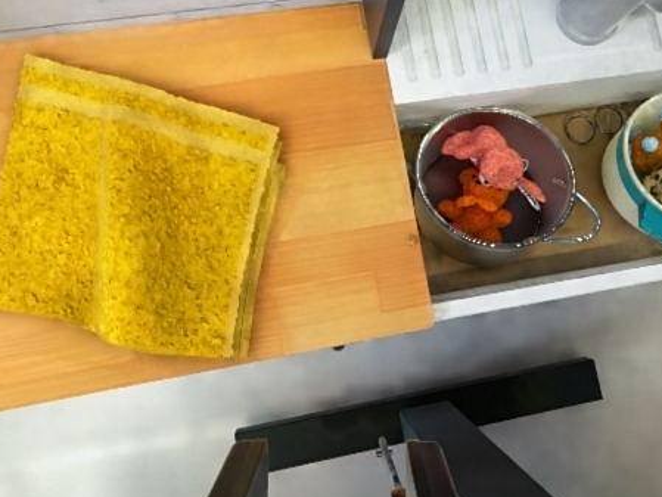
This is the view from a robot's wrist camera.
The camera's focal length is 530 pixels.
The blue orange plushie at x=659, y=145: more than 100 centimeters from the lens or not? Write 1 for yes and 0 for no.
0

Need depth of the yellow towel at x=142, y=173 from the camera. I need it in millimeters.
331

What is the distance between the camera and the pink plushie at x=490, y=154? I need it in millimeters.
412

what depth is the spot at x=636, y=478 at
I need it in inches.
37.9

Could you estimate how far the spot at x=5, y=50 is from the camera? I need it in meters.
0.368

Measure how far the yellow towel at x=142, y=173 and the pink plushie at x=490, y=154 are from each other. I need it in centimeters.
25.9

